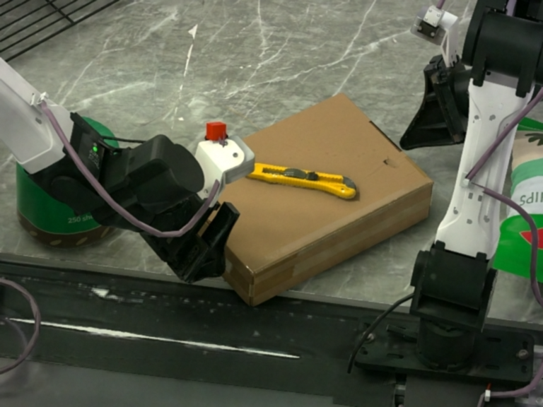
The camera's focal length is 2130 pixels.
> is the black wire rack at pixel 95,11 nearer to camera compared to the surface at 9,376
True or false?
False
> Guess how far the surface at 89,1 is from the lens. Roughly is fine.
Around 2.8 meters.
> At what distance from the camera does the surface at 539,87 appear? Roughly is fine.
2.5 meters or so.
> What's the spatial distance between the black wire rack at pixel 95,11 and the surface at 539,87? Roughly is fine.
Roughly 0.6 meters.
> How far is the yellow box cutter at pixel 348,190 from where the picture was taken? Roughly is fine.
Looks like 2.5 meters.
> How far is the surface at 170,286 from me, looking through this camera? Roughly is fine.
Around 2.5 meters.
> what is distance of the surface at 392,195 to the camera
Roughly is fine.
It's 2.5 meters away.
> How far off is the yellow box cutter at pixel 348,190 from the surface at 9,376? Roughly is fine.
Looks like 0.4 meters.
